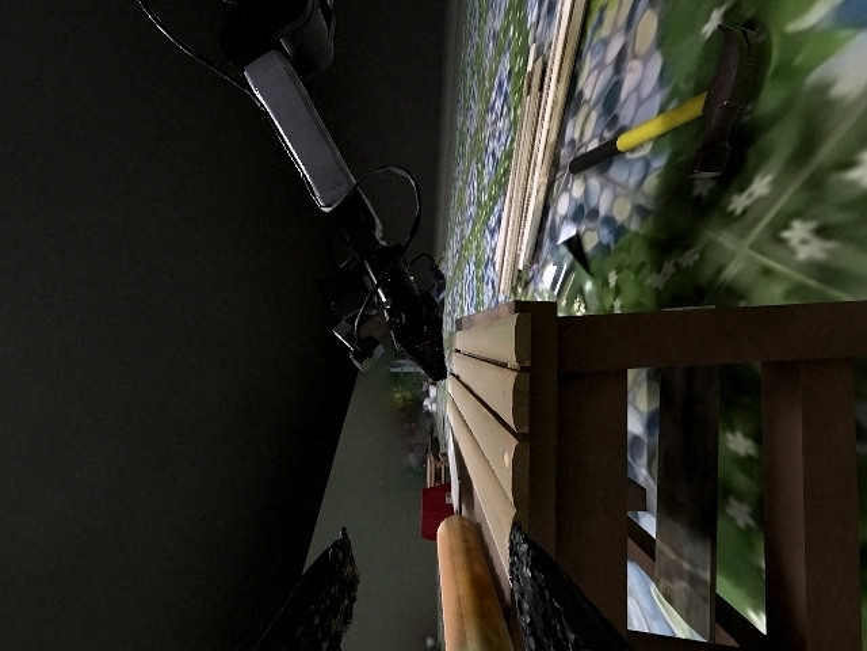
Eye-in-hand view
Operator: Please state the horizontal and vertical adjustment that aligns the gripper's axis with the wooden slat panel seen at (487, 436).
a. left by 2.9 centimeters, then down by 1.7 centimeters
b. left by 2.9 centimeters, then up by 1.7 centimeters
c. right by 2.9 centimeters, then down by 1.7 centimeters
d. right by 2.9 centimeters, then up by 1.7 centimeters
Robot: c.
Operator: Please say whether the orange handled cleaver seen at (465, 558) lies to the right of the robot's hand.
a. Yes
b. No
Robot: a.
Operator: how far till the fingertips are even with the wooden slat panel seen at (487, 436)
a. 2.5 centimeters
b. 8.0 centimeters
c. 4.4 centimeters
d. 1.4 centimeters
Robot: b.
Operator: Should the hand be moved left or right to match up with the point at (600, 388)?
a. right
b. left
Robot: a.
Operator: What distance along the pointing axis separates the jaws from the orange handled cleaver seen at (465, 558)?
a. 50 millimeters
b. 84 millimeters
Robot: b.
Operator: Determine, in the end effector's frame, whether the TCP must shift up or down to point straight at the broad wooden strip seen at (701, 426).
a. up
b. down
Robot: b.
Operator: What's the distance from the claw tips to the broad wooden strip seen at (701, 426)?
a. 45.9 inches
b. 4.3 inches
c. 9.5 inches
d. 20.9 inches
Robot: c.
